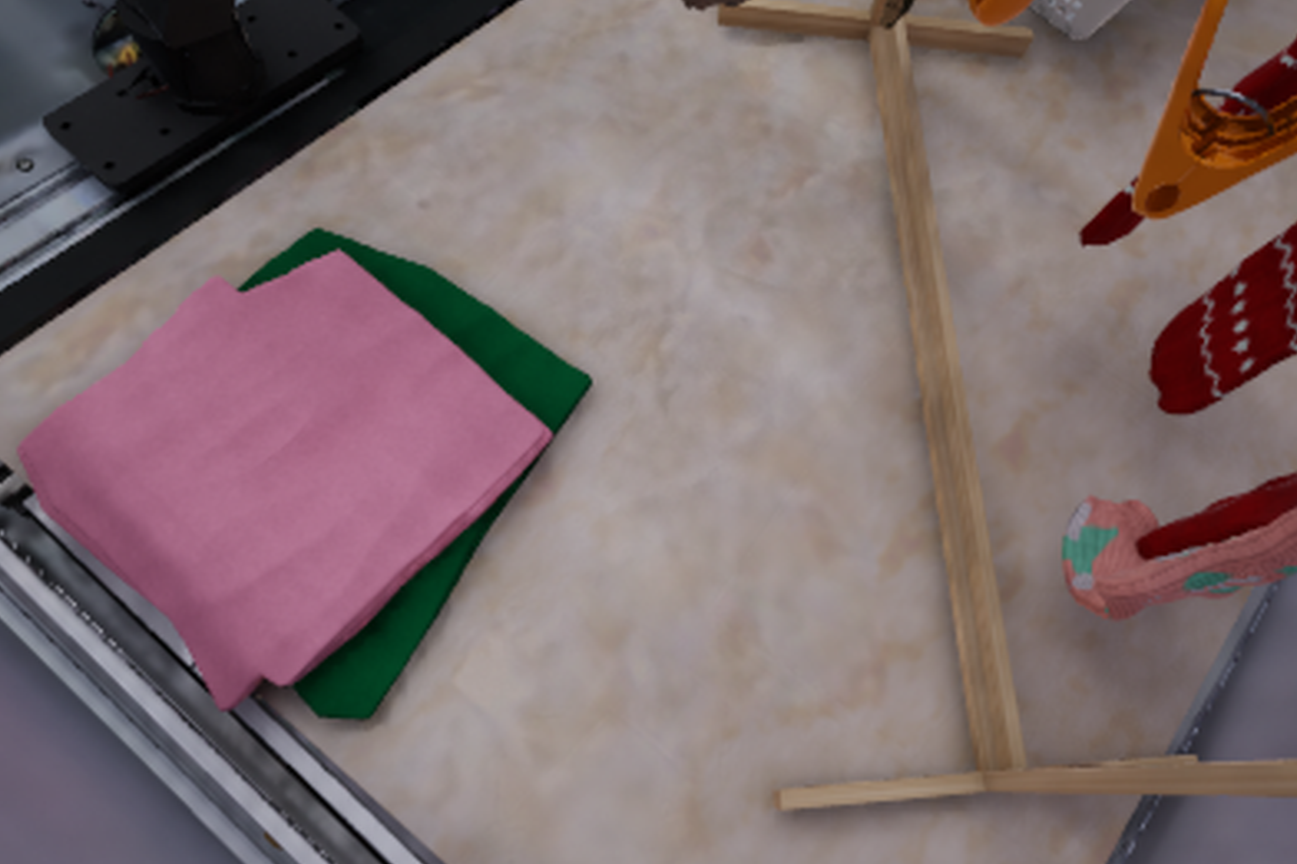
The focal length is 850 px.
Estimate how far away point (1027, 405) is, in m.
0.627
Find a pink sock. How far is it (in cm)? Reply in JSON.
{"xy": [1113, 531], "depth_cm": 51.1}
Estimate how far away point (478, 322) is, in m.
0.560
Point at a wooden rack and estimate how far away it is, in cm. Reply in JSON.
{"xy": [994, 729], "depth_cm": 50.9}
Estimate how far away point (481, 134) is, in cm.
61.9
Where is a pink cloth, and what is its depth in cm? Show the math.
Position in the image: (325, 422)
Edge pixels: (132, 586), (430, 323)
Apparent span = sqrt((430 - 132)**2 + (586 - 323)**2) = 397 px
True span ~ 22.0 cm
Depth = focal length * true span / apparent span = 850 * 22.0 / 397 = 47.1 cm
